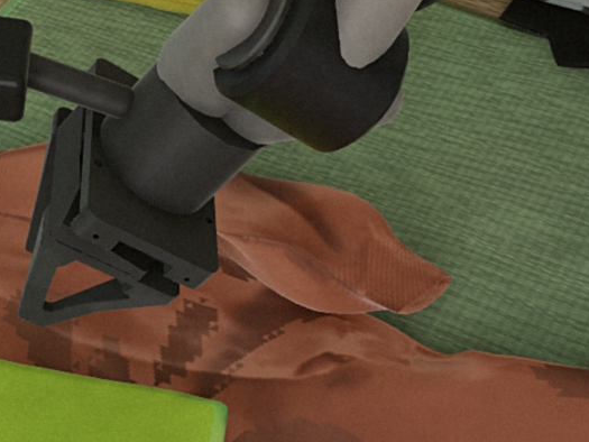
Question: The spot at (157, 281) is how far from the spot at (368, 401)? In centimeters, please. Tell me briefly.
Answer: Close to 17.7 cm.

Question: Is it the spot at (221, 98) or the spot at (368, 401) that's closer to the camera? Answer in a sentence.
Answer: The spot at (221, 98) is closer.

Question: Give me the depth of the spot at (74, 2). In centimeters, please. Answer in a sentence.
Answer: I'd say 80.4 cm.

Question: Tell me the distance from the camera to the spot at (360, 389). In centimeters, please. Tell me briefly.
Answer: About 57.5 cm from the camera.

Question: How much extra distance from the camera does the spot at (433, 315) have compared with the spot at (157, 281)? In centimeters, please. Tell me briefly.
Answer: 17.9 cm behind.

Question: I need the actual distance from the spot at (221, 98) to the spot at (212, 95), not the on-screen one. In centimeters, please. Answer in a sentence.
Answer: My estimate is 0.4 cm.

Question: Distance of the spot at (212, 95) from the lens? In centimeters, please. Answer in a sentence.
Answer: I'd say 39.7 cm.

